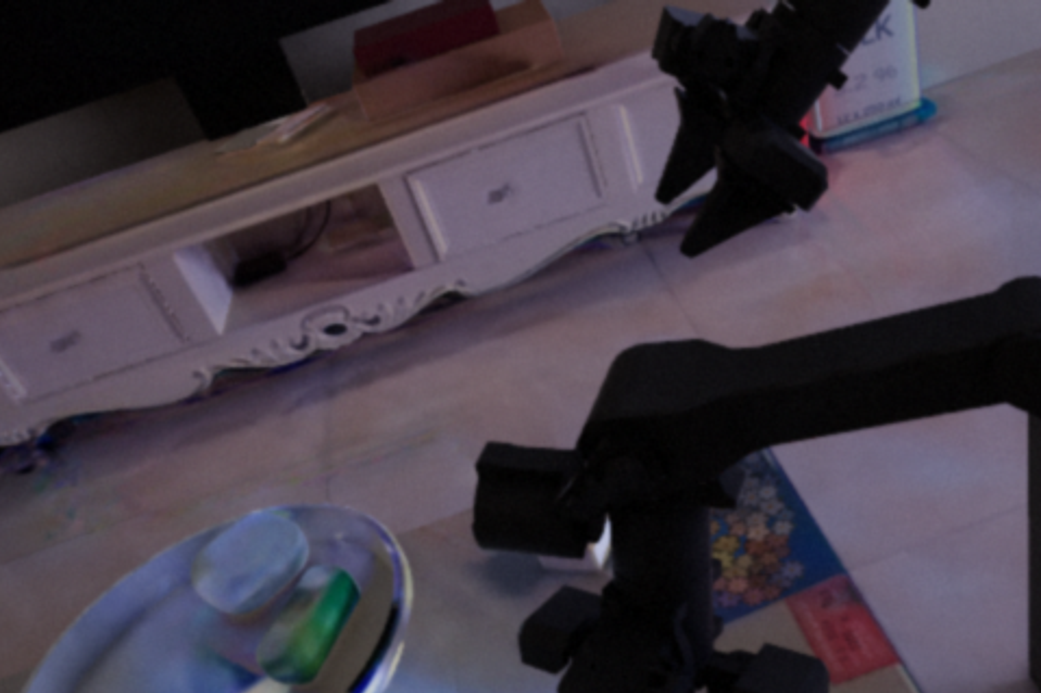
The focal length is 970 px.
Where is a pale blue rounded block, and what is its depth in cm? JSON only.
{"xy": [227, 568], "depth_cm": 77.1}
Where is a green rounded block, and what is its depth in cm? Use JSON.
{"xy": [314, 628], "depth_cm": 71.4}
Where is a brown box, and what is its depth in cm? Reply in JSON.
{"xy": [524, 44], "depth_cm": 203.5}
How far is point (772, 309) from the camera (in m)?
1.97
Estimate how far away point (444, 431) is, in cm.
193.8
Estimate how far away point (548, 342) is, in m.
2.10
